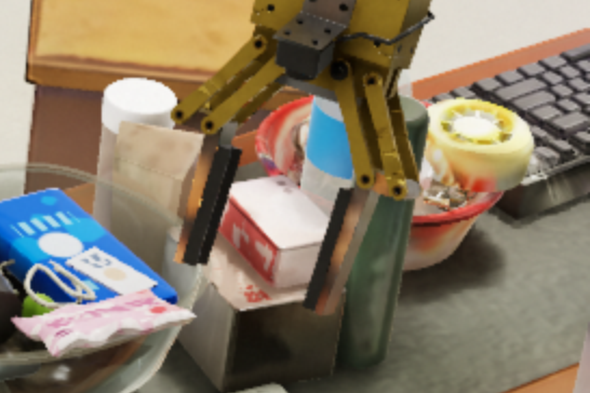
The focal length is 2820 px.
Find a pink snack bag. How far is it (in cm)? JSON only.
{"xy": [143, 318], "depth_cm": 169.4}
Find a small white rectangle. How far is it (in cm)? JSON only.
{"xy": [111, 268], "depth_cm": 177.6}
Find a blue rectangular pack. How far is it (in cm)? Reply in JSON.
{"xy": [22, 221], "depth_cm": 182.0}
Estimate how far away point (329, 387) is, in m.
1.818
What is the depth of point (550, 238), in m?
2.000
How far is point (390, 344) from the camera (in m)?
1.867
